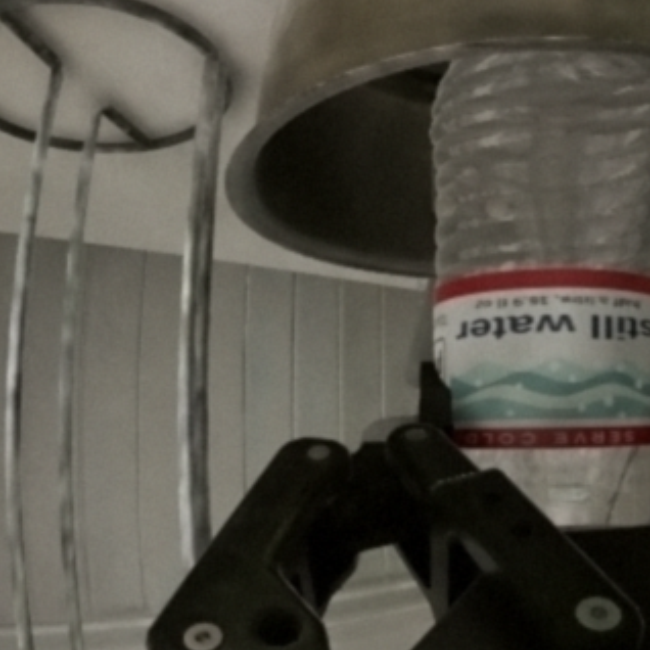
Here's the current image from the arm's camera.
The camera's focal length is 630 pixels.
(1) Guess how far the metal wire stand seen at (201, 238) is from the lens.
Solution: Along the camera's viewing axis, the metal wire stand seen at (201, 238) is 20.8 cm out.
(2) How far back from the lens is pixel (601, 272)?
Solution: From where the picture was taken, pixel (601, 272) is about 12.7 cm away.
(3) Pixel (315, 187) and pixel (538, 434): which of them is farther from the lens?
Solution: Between pixel (315, 187) and pixel (538, 434), the one lying at greater depth is pixel (315, 187).
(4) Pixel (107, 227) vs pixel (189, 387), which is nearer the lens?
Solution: Comparing how far pixel (107, 227) and pixel (189, 387) are from the camera, the nearer is pixel (189, 387).
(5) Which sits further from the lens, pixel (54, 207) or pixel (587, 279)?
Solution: Comparing pixel (587, 279) with pixel (54, 207), the object at greater depth is pixel (54, 207).
